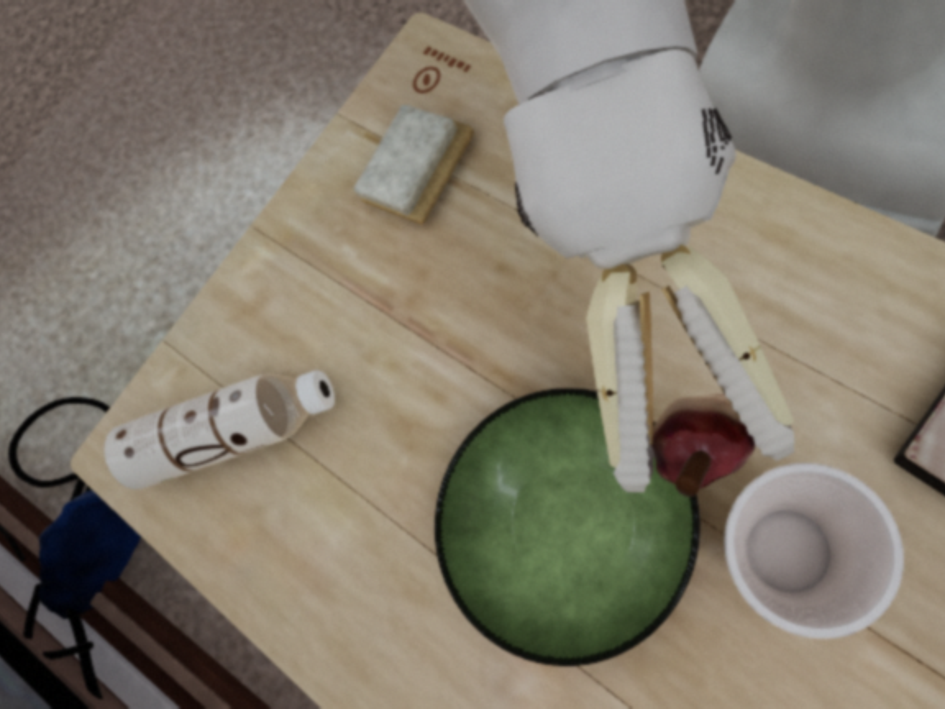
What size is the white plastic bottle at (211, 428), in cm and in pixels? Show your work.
True span: about 18.2 cm
Edges: (105, 465), (298, 398)
Span in pixels = sqrt((298 - 105)^2 + (465 - 398)^2) = 204 px
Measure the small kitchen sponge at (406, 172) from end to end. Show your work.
True span: about 11.0 cm
Edges: (385, 211), (439, 114)
Span in pixels = sqrt((439 - 385)^2 + (211 - 114)^2) = 111 px
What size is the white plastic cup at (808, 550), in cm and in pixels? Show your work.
True span: about 10.2 cm
Edges: (725, 550), (903, 550)
Span in pixels = 903 - 725 = 178 px
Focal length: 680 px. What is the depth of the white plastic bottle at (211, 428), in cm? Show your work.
Distance = focal length * true span / span in pixels = 680 * 18.2 / 204 = 60.7 cm
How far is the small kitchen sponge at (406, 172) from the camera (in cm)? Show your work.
Distance = focal length * true span / span in pixels = 680 * 11.0 / 111 = 67.4 cm
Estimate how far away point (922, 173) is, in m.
0.803
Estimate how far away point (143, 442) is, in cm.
59.9
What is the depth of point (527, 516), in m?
0.567
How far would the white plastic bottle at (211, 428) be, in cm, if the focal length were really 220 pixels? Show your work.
Distance = focal length * true span / span in pixels = 220 * 18.2 / 204 = 19.6 cm
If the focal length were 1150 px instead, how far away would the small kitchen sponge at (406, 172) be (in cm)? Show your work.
Distance = focal length * true span / span in pixels = 1150 * 11.0 / 111 = 114.0 cm
